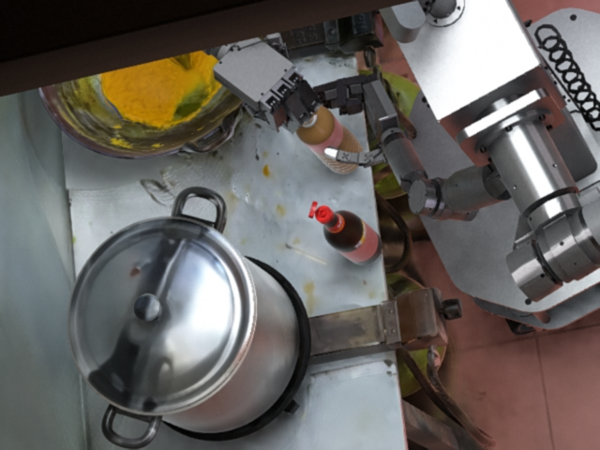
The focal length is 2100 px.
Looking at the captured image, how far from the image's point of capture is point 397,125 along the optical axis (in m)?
3.677

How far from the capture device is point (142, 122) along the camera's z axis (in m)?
3.926

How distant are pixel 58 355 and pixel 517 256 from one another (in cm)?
115.2

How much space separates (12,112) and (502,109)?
1.193 m

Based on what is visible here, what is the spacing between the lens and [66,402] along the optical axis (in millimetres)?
3927

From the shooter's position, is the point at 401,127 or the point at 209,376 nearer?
the point at 209,376

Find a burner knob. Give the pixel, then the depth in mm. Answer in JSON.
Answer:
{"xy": [457, 311], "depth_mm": 3729}

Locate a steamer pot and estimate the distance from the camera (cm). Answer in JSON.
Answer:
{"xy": [278, 326], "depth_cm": 363.5}

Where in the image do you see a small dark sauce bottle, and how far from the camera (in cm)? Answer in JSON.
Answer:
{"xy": [344, 230], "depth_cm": 369.8}

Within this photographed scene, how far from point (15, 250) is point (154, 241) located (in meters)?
0.403

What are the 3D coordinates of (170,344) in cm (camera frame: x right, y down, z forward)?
(-21.6, 19.8, 349.0)

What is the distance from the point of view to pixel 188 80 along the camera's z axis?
3952mm

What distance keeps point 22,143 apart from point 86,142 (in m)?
0.175

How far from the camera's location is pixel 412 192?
3.593 metres

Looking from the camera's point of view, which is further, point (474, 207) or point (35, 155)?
point (35, 155)

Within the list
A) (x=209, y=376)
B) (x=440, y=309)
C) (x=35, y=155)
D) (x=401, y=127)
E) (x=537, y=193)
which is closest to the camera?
(x=537, y=193)

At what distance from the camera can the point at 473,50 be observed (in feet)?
10.232

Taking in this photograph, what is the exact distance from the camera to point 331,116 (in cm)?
373.2

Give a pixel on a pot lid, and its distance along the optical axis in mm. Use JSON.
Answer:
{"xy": [132, 292], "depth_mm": 3529}

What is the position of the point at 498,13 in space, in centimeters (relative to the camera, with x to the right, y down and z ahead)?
(29.4, -31.4, 312.0)

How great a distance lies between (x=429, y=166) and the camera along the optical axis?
4.053 m
